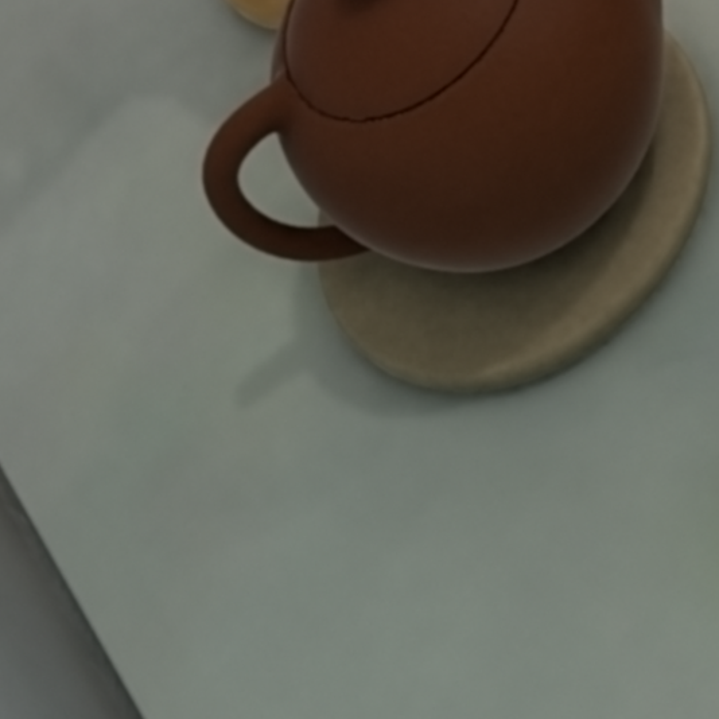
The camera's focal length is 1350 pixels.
| spatial distance the spot at 62,295 to the brown teapot at 572,62 | 8.0 inches |
| the spot at 317,617 depth value | 12.5 inches |
| nearest pick (the spot at 267,475, the spot at 716,389) | The spot at 716,389 |
| distance between the spot at 672,568 and the spot at 544,711 | 1.6 inches |
| camera-to-spot at 672,568 distance | 10.7 inches |
| lens-to-brown teapot at 572,62 distance | 10.5 inches |
